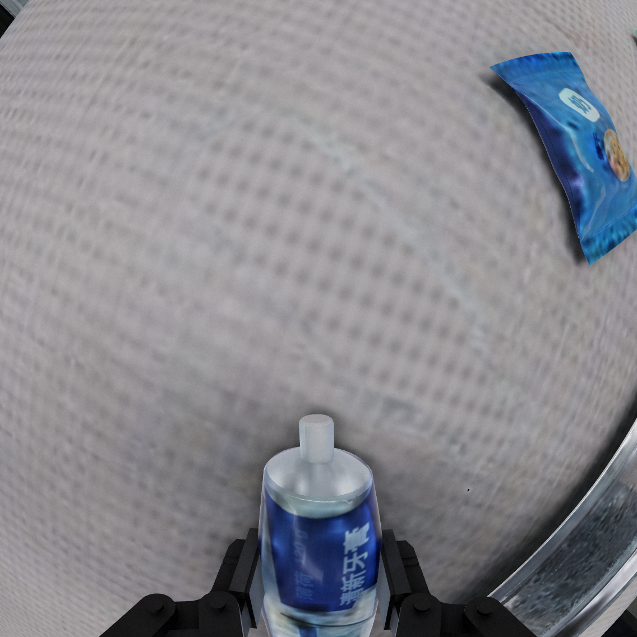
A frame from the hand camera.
[INFO] depth reading for point (524,587): 132 mm.
[INFO] point (295,611) to the blue small snack bag located at (593,172) straight line: 211 mm.
[INFO] the blue small snack bag located at (593,172) distance from viewpoint: 99 mm.
[INFO] point (481,610) compared to point (259,547), nearer: Point (481,610).
[INFO] camera range to point (253,621): 80 mm.
[INFO] point (175,608) z distance from camera: 67 mm.
[INFO] distance camera to point (532,630): 140 mm.
